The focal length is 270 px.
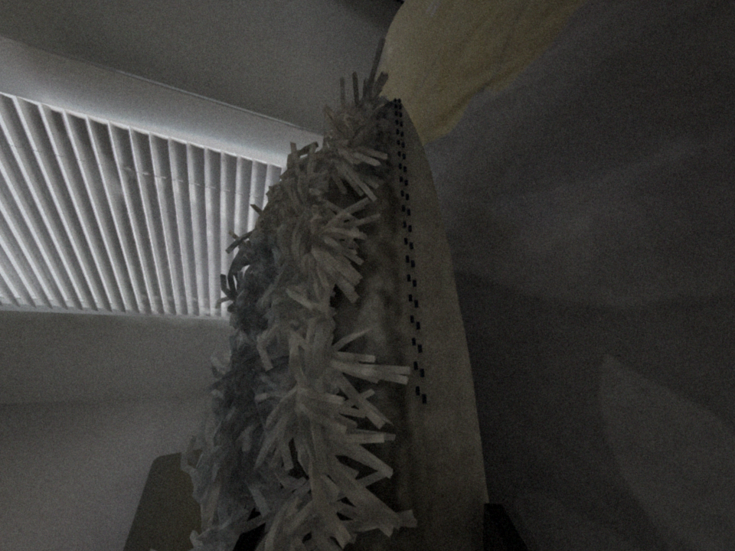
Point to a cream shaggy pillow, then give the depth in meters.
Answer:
[378,477], 0.093 meters

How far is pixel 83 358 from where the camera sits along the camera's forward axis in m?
1.39

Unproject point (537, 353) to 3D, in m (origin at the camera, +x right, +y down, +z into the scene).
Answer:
(0.103, 0.048, 0.158)

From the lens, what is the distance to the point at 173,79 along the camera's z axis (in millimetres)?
760

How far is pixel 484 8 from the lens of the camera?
228 millimetres

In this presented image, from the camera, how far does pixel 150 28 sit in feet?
2.27

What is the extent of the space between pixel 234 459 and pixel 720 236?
209 mm

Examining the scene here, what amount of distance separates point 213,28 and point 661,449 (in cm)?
107.0

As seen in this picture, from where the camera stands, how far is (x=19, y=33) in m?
0.66

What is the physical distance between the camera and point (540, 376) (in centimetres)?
15.5

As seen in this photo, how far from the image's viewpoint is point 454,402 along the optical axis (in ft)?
0.39

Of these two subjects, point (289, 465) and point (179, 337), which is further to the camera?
point (179, 337)

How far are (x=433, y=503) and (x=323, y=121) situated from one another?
100.8cm

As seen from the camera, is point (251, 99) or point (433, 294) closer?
point (433, 294)

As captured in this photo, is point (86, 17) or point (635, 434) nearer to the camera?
point (635, 434)

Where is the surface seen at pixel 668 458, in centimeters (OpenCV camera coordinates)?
(12.2, 7.4, 10.4)

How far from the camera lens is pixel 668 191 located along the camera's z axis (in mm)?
113

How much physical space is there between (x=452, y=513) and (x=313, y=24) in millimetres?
1021
